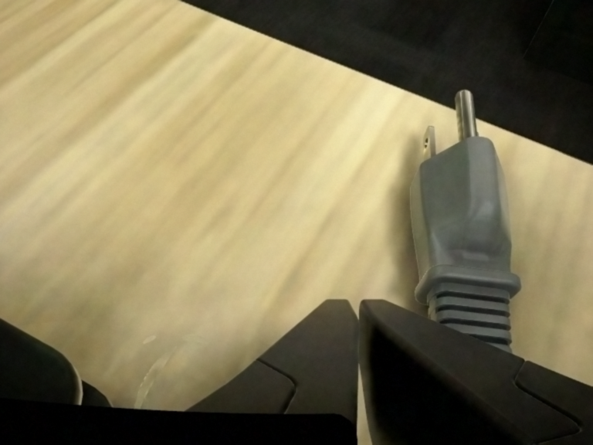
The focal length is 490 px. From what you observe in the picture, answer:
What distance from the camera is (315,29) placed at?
5.031ft

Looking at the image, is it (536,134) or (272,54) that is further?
(536,134)

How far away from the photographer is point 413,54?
1496 mm

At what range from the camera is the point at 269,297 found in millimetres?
121

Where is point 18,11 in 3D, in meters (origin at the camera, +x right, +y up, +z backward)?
(-0.101, 0.076, -0.179)

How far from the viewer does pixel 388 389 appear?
0.063 meters

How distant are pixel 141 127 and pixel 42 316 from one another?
0.063 meters

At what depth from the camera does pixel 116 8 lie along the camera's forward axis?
7.22 inches

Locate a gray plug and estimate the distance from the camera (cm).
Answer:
(476,254), 11.3 cm

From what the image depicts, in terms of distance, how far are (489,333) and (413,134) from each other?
0.073 meters

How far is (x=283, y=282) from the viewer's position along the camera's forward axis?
4.88 inches

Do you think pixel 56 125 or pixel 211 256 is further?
pixel 56 125

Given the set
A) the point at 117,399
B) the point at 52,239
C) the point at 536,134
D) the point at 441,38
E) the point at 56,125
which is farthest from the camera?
the point at 441,38

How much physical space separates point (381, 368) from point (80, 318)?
0.079m

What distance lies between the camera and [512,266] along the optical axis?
0.131 m

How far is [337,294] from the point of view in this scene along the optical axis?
12.3 cm

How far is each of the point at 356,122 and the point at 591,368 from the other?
9.3cm

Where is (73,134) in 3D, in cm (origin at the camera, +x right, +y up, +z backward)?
(-6.6, 2.6, -14.7)
